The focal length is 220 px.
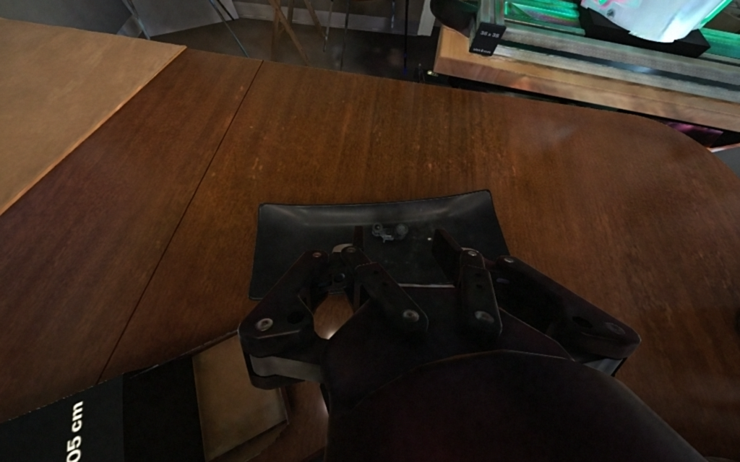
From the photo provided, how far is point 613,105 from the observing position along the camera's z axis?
1.219ft

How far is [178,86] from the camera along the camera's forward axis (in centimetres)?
32.7

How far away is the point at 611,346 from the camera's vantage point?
7.5cm

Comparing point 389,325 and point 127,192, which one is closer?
point 389,325

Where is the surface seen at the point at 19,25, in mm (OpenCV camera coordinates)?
(-576, -338, 355)

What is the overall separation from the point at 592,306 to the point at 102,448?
0.263 meters

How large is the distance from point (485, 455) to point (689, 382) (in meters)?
0.378

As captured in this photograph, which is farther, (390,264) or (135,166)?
(135,166)

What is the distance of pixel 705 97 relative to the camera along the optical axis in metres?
0.360

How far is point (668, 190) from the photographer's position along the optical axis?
12.21 inches

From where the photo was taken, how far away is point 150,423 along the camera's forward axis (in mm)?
143

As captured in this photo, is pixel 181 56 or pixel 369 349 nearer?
pixel 369 349

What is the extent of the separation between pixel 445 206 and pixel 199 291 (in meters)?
0.279

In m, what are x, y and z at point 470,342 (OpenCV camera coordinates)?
(0.033, 0.037, 0.072)

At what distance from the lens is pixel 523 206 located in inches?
11.18

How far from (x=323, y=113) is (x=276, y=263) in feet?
0.777

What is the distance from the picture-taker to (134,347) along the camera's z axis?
7.82 inches
